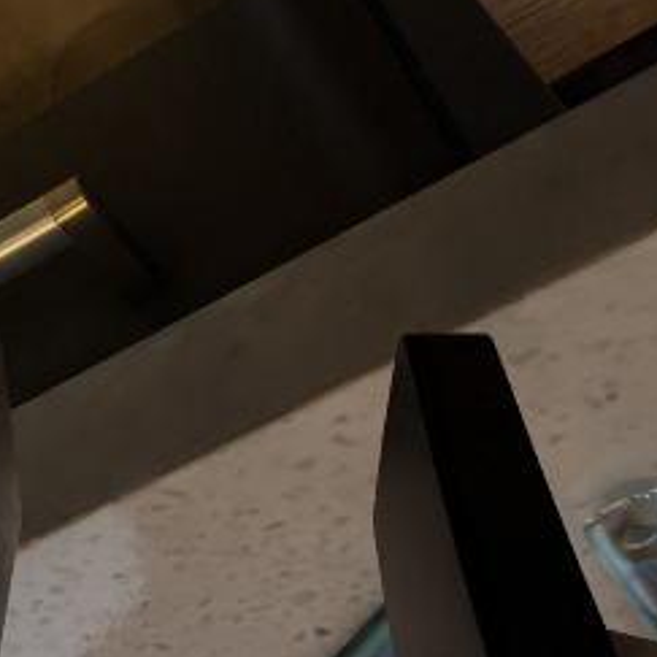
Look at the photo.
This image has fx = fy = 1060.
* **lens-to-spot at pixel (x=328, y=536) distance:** 19.8cm
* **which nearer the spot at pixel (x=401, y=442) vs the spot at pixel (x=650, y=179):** the spot at pixel (x=401, y=442)
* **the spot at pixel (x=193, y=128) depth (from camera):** 28.3cm
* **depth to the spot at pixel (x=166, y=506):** 18.4cm
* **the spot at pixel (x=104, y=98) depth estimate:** 32.1cm
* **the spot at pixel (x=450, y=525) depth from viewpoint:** 6.6cm
